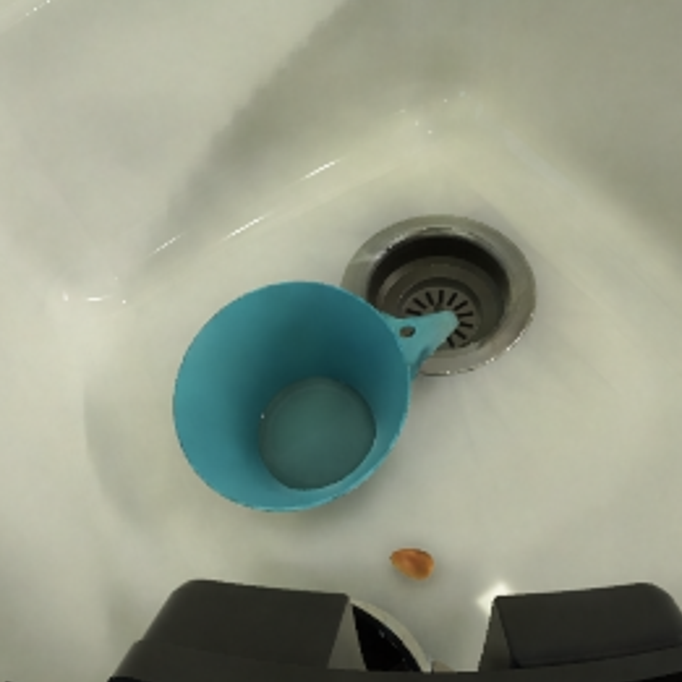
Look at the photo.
The teal cup at (257, 432) closer than point (233, 474)?

No

How much distance separates the camera from point (414, 341)? Tell me briefly.

The distance between the lens and point (414, 341) is 7.3 inches.

Depth of point (314, 361) from the viewer? Tell me briefly.

The camera sees point (314, 361) at a depth of 9.3 inches.

From where this photo was taken, how far away is point (236, 445)? Tell me briefly.

The picture puts point (236, 445) at a depth of 8.3 inches.

